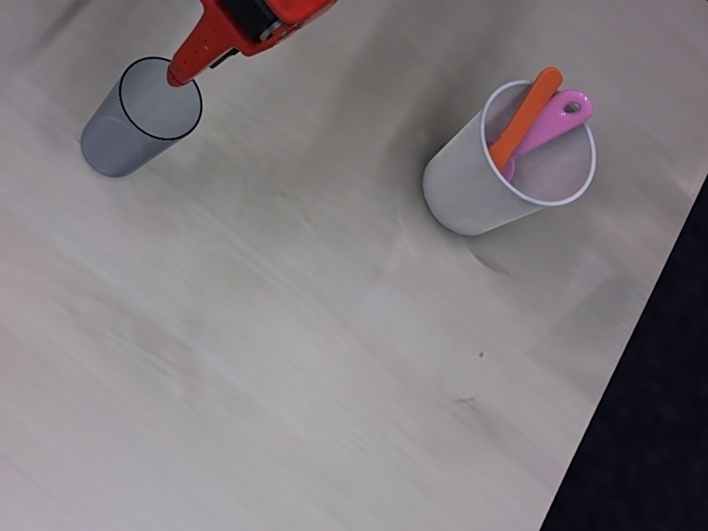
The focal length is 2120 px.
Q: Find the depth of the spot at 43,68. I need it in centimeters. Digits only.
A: 111.4
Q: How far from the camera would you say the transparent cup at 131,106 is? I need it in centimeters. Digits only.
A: 111.2
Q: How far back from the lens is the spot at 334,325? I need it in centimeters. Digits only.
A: 114.8
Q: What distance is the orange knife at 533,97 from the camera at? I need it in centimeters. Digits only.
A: 115.4
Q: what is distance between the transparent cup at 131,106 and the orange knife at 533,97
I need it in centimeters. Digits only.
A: 21.9
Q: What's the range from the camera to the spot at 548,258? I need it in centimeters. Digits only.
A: 123.1
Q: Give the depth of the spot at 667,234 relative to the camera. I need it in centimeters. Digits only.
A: 127.9
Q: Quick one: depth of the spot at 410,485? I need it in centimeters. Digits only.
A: 113.9
